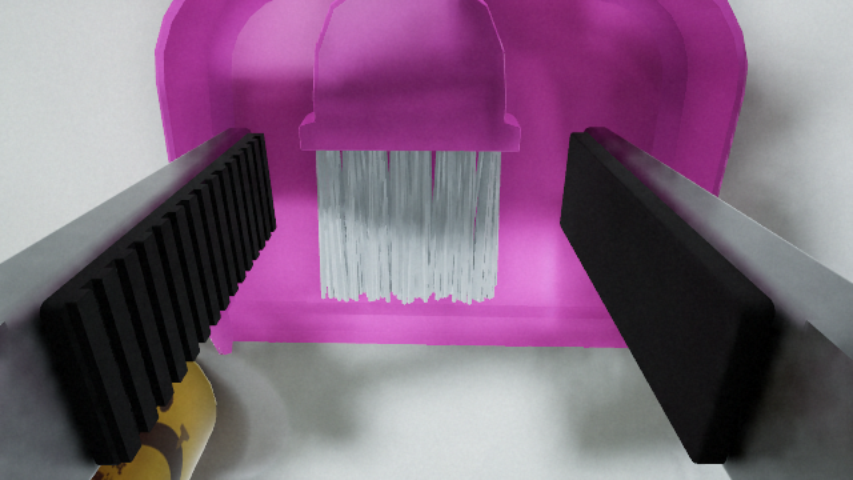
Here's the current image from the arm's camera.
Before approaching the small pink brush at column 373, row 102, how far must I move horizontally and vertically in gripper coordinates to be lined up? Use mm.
10 millimetres left, 12 millimetres up
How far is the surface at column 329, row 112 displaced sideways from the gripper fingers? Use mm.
20 millimetres left
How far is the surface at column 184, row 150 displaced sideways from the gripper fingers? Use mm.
54 millimetres left
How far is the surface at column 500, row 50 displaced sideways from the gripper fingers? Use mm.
18 millimetres right
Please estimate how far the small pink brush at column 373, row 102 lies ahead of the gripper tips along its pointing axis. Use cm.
1.2 centimetres
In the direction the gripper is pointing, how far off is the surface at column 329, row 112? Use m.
0.013 metres
